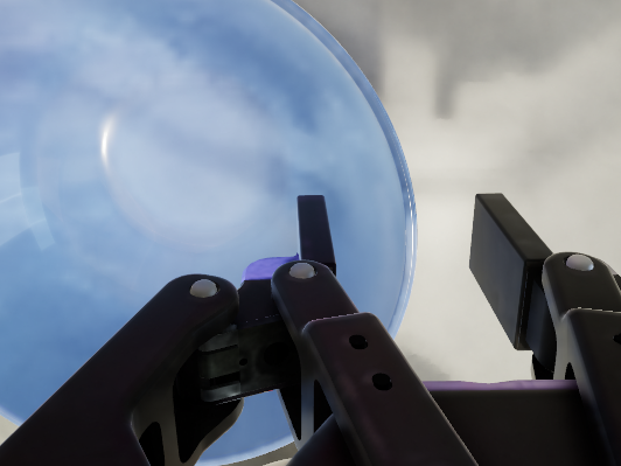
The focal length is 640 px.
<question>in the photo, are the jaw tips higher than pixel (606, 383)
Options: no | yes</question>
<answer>yes</answer>
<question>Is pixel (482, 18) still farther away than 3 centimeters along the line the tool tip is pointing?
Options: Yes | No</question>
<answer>Yes</answer>
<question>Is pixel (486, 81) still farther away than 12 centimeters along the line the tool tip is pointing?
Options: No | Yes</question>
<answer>No</answer>
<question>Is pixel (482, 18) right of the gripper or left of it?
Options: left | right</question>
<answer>right</answer>
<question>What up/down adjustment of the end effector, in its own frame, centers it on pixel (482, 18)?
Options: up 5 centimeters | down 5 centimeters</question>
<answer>up 5 centimeters</answer>
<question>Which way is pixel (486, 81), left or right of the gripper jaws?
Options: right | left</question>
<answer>right</answer>
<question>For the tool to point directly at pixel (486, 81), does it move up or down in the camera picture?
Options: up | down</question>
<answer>up</answer>
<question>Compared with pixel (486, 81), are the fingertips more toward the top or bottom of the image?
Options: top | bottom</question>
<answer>bottom</answer>
